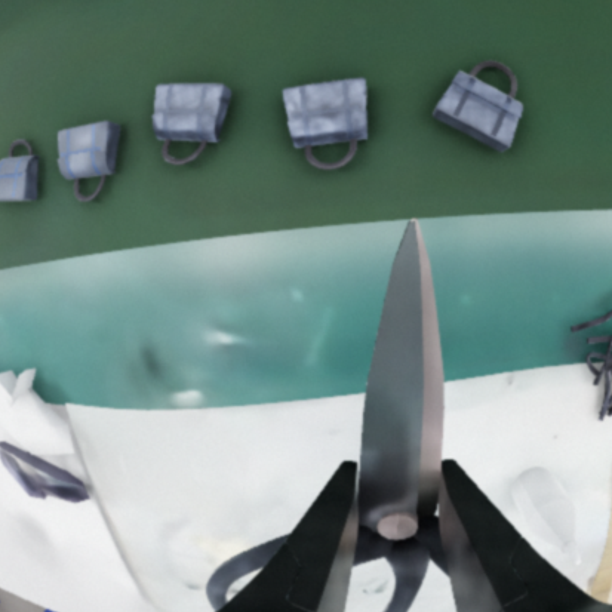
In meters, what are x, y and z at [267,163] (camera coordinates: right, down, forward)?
(-0.024, -0.082, 0.235)

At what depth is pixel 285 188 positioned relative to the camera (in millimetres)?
236

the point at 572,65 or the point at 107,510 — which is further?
the point at 107,510

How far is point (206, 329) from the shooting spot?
0.849 feet

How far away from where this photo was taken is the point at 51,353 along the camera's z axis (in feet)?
0.94

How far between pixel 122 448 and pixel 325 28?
318 millimetres

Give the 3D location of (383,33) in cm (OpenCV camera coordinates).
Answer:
(4.0, -16.1, 20.9)

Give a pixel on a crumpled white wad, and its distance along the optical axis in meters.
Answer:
(21,400), 0.284 meters

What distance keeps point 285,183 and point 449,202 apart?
0.311 feet

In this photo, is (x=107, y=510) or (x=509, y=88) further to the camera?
(x=107, y=510)

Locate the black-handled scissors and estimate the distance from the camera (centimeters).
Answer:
(391, 473), 9.6 centimeters

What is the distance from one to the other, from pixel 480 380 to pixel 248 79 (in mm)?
231

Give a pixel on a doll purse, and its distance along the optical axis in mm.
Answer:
[335, 123], 209 mm

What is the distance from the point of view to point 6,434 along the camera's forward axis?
316mm

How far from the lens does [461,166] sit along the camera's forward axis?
0.22 meters

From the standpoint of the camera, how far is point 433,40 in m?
0.20

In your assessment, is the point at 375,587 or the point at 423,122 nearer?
the point at 423,122

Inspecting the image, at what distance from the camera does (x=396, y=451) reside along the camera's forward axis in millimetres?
93

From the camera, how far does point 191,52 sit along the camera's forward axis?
230mm

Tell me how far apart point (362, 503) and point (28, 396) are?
306mm
